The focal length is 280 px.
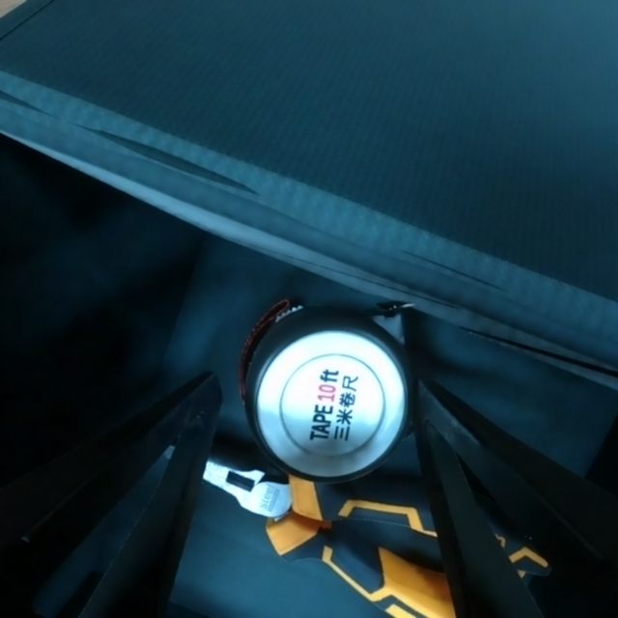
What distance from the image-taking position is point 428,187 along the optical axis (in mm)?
40

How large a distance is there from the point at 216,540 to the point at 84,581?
0.063m

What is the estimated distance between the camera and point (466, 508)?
2.84 inches

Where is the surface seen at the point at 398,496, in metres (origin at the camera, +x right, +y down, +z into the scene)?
(0.034, 0.071, 0.104)

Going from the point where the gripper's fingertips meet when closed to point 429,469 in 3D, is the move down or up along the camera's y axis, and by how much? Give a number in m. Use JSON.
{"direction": "down", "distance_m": 0.019}

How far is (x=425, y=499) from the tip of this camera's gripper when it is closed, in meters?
0.061

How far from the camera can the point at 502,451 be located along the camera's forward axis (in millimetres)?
54

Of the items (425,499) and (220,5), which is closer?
(220,5)

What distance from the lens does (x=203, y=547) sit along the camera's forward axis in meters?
0.128

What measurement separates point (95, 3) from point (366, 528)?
0.178 m

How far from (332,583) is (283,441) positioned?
102mm

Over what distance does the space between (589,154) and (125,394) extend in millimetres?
141

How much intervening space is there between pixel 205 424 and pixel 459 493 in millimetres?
75

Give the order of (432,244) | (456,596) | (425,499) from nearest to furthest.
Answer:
(432,244), (456,596), (425,499)

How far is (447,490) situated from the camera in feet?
0.245

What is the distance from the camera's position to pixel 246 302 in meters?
0.118

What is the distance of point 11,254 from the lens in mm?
49

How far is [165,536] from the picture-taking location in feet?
0.229

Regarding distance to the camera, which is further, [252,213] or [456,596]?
[456,596]

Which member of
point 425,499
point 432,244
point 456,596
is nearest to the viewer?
point 432,244

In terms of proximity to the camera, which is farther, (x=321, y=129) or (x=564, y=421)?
(x=564, y=421)

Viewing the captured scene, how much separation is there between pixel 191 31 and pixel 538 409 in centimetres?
16.1

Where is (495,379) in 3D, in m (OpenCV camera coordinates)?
(0.078, 0.029, 0.115)

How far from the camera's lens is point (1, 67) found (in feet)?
0.125

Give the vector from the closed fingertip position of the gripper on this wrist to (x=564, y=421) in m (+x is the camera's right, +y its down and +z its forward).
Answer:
(0.105, 0.020, 0.019)

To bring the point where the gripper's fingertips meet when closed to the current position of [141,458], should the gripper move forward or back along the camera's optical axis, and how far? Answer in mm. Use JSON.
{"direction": "back", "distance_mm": 40}

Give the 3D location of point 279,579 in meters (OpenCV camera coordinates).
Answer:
(-0.014, 0.126, 0.128)
